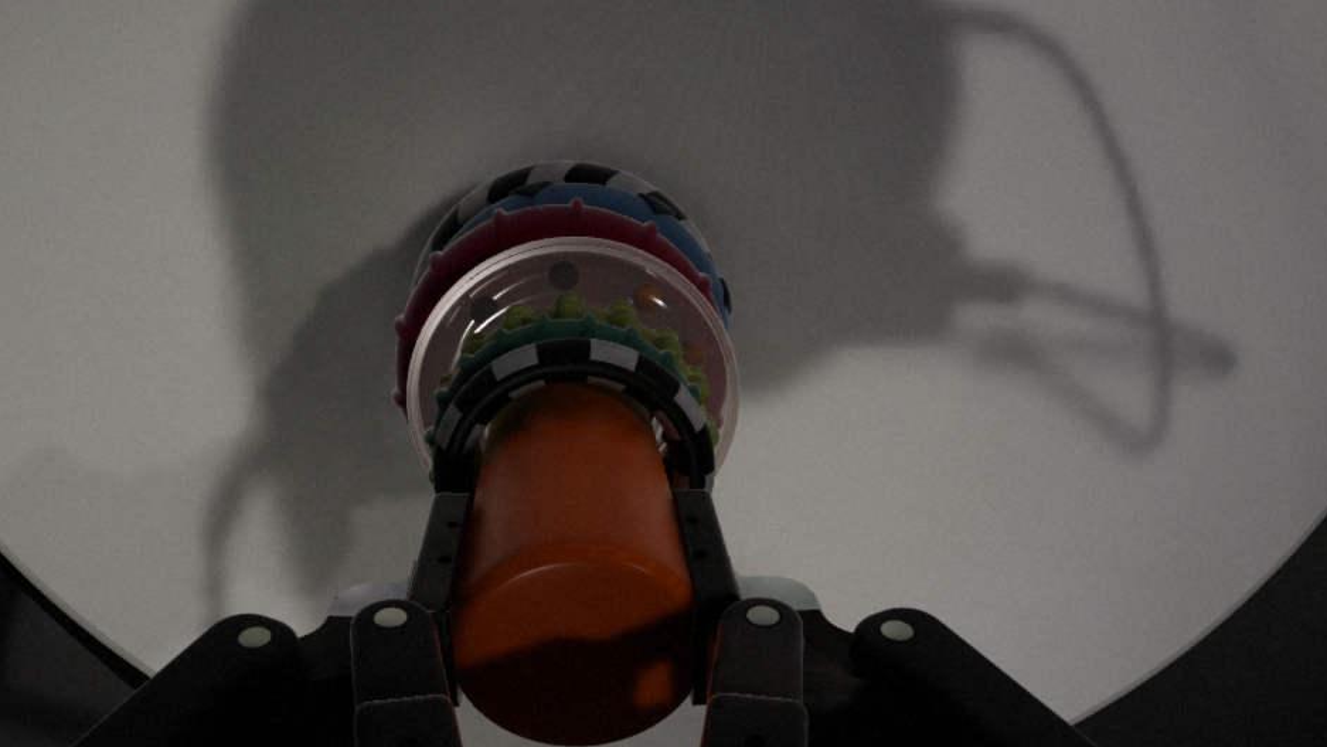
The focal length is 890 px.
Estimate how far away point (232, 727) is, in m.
0.118
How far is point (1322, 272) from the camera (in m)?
0.323
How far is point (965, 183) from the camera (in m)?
0.313
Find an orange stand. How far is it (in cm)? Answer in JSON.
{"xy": [565, 583], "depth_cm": 12.5}
